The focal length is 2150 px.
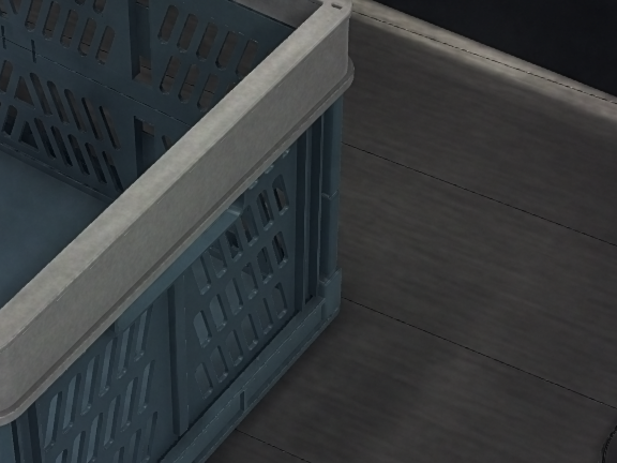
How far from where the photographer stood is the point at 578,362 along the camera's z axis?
812 mm

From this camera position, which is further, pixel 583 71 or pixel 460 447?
pixel 583 71

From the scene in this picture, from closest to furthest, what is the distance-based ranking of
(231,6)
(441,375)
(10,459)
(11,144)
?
1. (10,459)
2. (231,6)
3. (441,375)
4. (11,144)

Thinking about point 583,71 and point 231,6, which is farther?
point 583,71

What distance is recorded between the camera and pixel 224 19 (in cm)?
75.5

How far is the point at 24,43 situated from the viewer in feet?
2.721

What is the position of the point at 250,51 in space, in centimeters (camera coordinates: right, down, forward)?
(-2.5, -7.8, 93.4)

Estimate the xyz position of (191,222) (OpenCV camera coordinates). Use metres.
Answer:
(-0.037, -0.003, 0.682)

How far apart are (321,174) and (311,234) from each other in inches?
1.21

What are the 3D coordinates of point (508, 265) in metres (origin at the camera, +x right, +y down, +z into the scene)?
(0.079, 0.013, 0.847)

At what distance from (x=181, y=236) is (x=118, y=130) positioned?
0.516ft

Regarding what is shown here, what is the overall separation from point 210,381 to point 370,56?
218 mm

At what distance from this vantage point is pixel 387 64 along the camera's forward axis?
3.050ft

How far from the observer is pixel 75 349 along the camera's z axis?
2.121 feet

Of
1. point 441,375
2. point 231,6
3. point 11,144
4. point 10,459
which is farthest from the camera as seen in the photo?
point 11,144

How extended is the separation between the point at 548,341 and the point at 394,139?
124 mm

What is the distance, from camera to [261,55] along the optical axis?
75.5cm

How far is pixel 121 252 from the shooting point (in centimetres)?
65.0

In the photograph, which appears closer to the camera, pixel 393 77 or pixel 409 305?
pixel 409 305

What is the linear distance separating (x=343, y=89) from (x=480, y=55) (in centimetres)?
21.2

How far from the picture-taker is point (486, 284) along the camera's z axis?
0.840m

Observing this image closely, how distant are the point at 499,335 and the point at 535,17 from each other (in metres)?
0.161

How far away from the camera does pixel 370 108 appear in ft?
2.984
